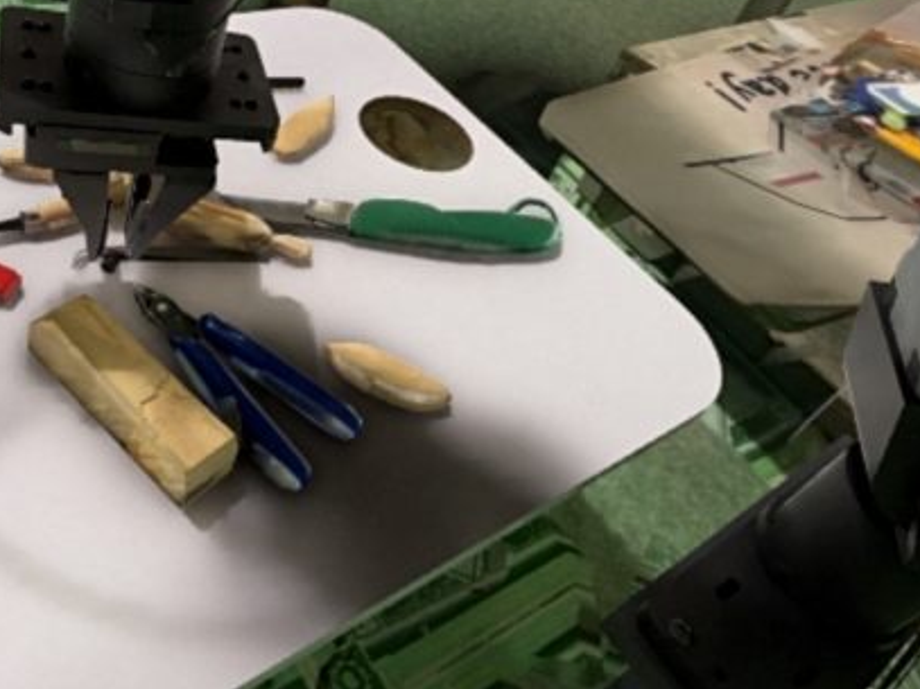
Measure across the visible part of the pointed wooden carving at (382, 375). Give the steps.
Physical size ≈ 6.3 cm
Edge pixels: (323, 345), (444, 406)
Apparent size = √((444 − 323)² + (406 − 345)²) = 136 px
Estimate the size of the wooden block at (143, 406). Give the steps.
Physical size ≈ 9.7 cm
Edge pixels: (52, 310), (214, 481)
Apparent size = √((214 − 52)² + (481 − 310)²) = 236 px
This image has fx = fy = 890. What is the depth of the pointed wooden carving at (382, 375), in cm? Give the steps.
Depth = focal length × physical size ÷ apparent size = 890 × 6.3 ÷ 136 = 41.2 cm
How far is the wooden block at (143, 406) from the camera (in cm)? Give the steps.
Depth = focal length × physical size ÷ apparent size = 890 × 9.7 ÷ 236 = 36.6 cm
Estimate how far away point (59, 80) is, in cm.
32.0
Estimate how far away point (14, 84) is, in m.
0.311
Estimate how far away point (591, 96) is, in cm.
75.1
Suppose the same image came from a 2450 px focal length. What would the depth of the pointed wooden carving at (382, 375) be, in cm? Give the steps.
Depth = focal length × physical size ÷ apparent size = 2450 × 6.3 ÷ 136 = 113.5 cm
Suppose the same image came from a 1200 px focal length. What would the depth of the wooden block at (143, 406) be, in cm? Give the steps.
Depth = focal length × physical size ÷ apparent size = 1200 × 9.7 ÷ 236 = 49.3 cm
